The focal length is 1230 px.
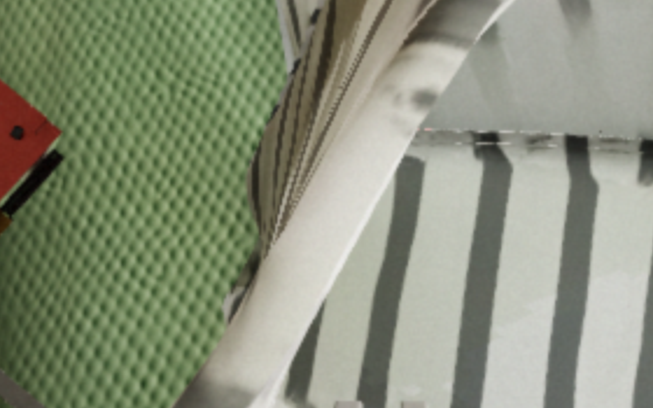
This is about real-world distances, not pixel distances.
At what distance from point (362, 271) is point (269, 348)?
29.8 centimetres

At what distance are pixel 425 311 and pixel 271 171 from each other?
2.89 inches

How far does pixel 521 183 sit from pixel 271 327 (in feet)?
1.02

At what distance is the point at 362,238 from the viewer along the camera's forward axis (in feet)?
1.46

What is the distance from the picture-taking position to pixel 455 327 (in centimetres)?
43.2

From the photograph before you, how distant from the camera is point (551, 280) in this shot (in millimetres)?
434

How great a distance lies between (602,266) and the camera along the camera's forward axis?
0.44m

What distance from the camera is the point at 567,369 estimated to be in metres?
0.42

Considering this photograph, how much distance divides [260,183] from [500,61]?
113 mm

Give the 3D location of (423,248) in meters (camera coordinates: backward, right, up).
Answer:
(-0.442, 0.035, -0.016)

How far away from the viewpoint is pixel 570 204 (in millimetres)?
442

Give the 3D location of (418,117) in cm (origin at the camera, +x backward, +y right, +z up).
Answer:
(-15.5, 1.2, 1.1)

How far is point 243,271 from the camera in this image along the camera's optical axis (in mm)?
455

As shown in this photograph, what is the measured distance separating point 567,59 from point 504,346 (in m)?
0.12

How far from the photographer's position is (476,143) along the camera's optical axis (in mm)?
444

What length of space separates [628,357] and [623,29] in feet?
0.46

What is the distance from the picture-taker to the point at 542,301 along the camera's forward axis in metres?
0.43

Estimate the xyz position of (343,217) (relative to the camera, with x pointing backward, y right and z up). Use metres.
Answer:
(-0.150, 0.002, -0.002)
